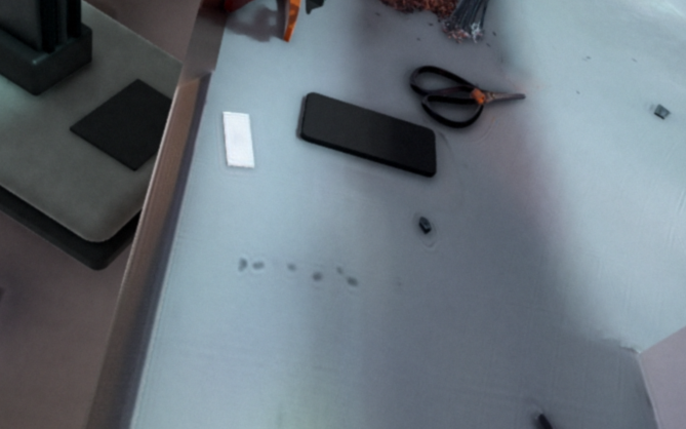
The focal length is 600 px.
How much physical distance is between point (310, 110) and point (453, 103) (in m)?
0.195

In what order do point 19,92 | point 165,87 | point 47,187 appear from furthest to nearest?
point 165,87
point 19,92
point 47,187

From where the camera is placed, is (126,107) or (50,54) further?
(126,107)

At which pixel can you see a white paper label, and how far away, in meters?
[237,146], 0.577 meters

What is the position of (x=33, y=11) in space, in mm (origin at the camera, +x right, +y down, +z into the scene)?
(-530, -347, 1036)

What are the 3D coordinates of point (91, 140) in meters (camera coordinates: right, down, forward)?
(-0.467, -0.138, 1.122)

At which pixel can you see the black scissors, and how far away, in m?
[477,95], 0.741 m

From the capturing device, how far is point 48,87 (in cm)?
115.9

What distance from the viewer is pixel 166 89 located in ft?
4.163

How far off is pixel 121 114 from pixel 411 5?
0.641 metres

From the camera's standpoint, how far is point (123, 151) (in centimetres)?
113.0

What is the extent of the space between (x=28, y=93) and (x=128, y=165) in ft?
0.801

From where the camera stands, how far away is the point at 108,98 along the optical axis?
1.203m

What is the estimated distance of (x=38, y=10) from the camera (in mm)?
1038

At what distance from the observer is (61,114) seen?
1142 millimetres

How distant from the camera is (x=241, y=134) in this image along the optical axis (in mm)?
588

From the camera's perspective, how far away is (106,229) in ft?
3.488

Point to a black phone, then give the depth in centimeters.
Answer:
[406,138], 65.6 centimeters

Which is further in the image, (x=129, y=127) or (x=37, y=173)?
(x=129, y=127)

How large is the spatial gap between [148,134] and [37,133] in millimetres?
192
